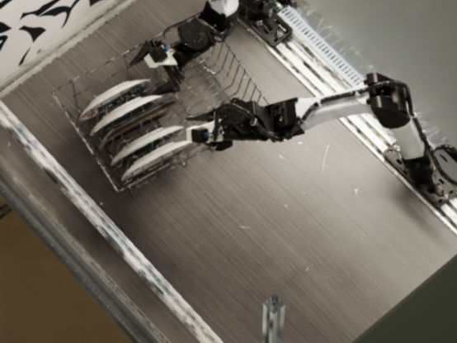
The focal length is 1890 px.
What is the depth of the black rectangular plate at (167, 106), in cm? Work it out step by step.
Actual size ≈ 21.2 cm
Edge pixels: (101, 141), (178, 100)
Apparent size = √((178 - 101)² + (141 - 100)²) = 87 px
Depth = focal length · actual size / apparent size = 1890 · 21.2 / 87 = 460.6 cm
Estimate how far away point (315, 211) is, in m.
4.662
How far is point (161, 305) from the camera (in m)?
4.531
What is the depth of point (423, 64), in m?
4.872
